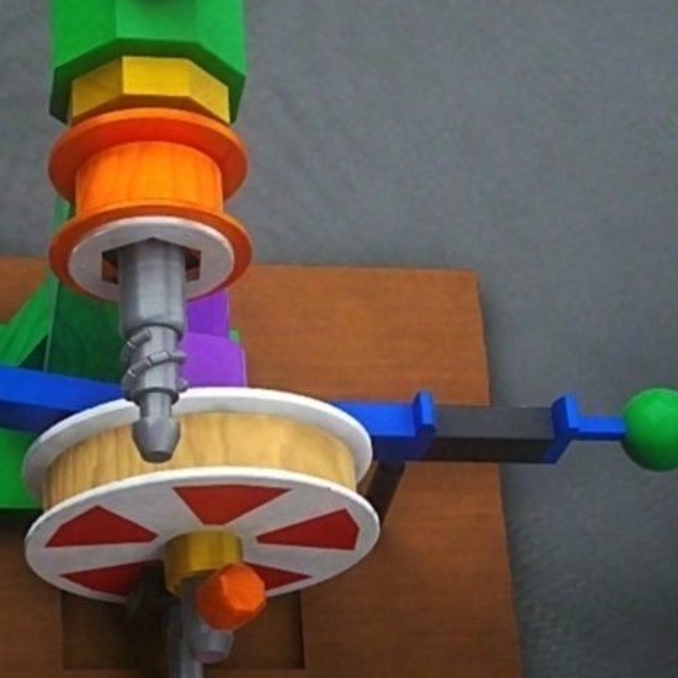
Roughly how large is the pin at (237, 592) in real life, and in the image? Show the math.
Physical size ≈ 1.3 cm
Opposite edges: (205, 620), (257, 575)
Apparent size = √((257 - 205)² + (620 - 575)²) = 69 px
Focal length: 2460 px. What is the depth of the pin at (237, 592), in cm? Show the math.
Depth = focal length · physical size / apparent size = 2460 · 1.3 / 69 = 46.3 cm
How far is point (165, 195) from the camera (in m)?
0.393
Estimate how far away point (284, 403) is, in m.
0.482
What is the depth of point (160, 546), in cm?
49.9
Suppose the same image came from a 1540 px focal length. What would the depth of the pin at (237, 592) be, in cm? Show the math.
Depth = focal length · physical size / apparent size = 1540 · 1.3 / 69 = 29.0 cm
